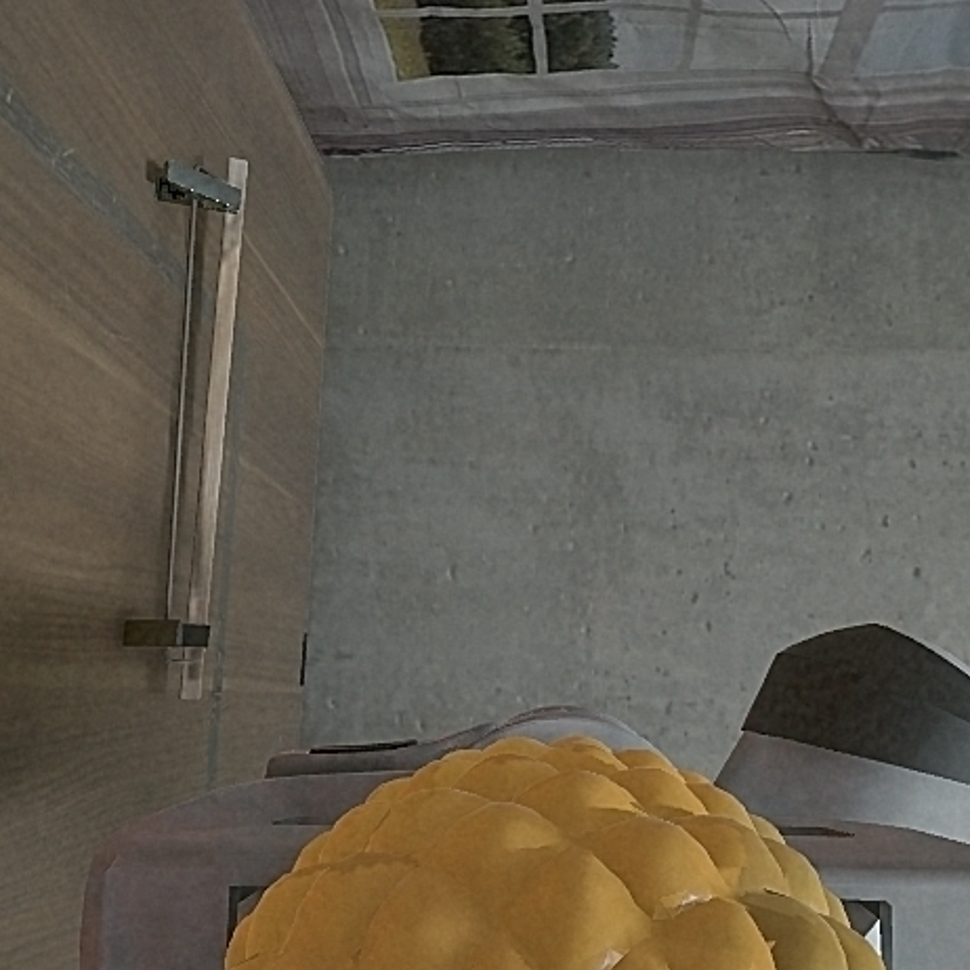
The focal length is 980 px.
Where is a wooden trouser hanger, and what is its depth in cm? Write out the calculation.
Pixel: (187, 183)
Endpoints: (163, 652), (202, 163)
Size in the image = √((202 - 163)² + (652 - 163)²) = 491 px
Real size ≈ 29.6 cm
Depth = focal length × real size / size in the image = 980 × 29.6 / 491 = 59.1 cm
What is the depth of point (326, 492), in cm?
98.5
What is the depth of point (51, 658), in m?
0.498
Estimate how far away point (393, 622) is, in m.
0.962
